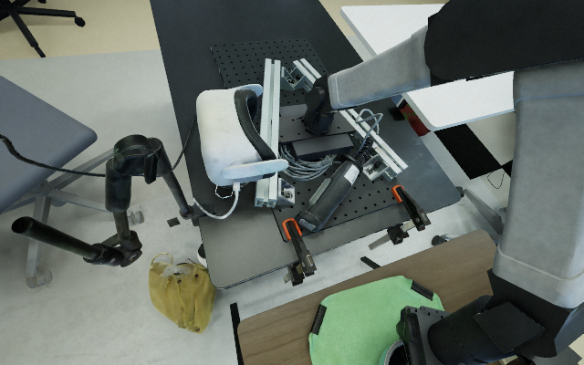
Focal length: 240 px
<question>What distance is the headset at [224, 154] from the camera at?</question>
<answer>34.6cm</answer>
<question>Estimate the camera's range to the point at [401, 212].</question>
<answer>53.9cm</answer>
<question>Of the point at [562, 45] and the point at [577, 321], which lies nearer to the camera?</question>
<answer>The point at [562, 45]</answer>
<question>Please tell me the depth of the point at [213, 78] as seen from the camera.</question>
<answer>63.4cm</answer>
